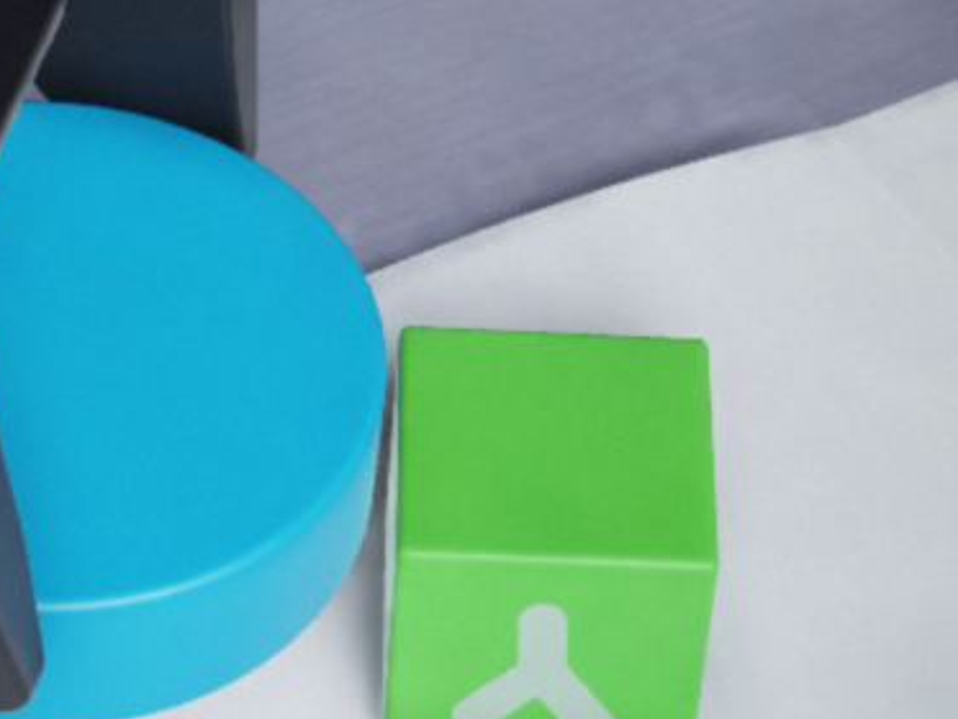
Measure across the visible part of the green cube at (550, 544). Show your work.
True span ≈ 2.8 cm
Edge pixels: (385, 539), (718, 551)
Apparent span = √((718 − 385)² + (551 − 539)²) = 333 px
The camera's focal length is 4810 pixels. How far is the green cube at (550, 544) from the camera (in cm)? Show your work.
Depth = focal length × true span / apparent span = 4810 × 2.8 / 333 = 40.4 cm
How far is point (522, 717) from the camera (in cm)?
41.0
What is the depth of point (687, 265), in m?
0.46
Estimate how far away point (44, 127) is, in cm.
37.3
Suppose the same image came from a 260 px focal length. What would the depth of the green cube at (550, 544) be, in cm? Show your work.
Depth = focal length × true span / apparent span = 260 × 2.8 / 333 = 2.2 cm
